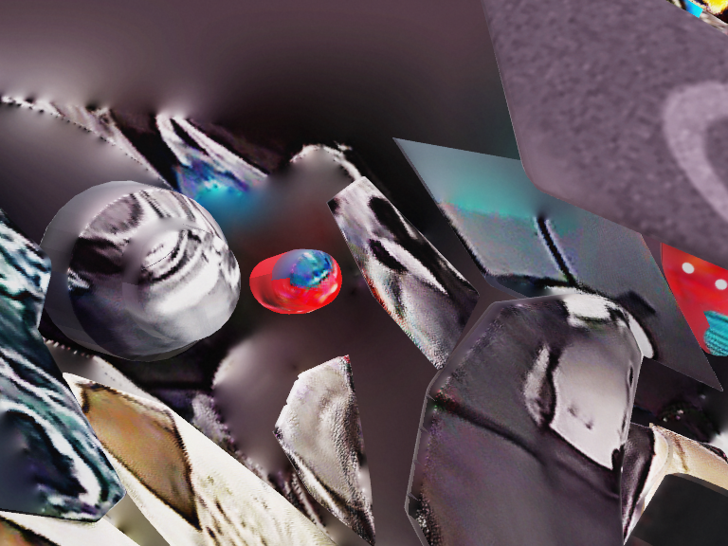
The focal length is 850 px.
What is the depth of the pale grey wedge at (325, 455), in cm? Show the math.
Actual span ≈ 5.3 cm
Edge pixels: (291, 462), (364, 449)
Apparent span = √((364 - 291)² + (462 - 449)²) = 74 px
Depth = focal length × actual span / apparent span = 850 × 5.3 / 74 = 60.9 cm
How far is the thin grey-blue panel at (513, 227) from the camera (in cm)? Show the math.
Actual span ≈ 24.9 cm
Edge pixels: (409, 164), (696, 339)
Apparent span = √((696 - 409)² + (339 - 164)²) = 336 px
Depth = focal length × actual span / apparent span = 850 × 24.9 / 336 = 63.0 cm
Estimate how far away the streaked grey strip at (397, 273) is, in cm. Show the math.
Actual span ≈ 6.2 cm
Edge pixels: (372, 295), (431, 244)
Apparent span = √((431 - 372)² + (295 - 244)²) = 78 px
Depth = focal length × actual span / apparent span = 850 × 6.2 / 78 = 67.6 cm
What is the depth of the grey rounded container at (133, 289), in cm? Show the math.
Actual span ≈ 13.6 cm
Edge pixels: (115, 356), (162, 188)
Apparent span = √((162 - 115)² + (356 - 188)²) = 174 px
Depth = focal length × actual span / apparent span = 850 × 13.6 / 174 = 66.4 cm
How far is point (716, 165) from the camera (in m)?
0.533
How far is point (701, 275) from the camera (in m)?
0.588
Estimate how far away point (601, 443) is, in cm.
57.0
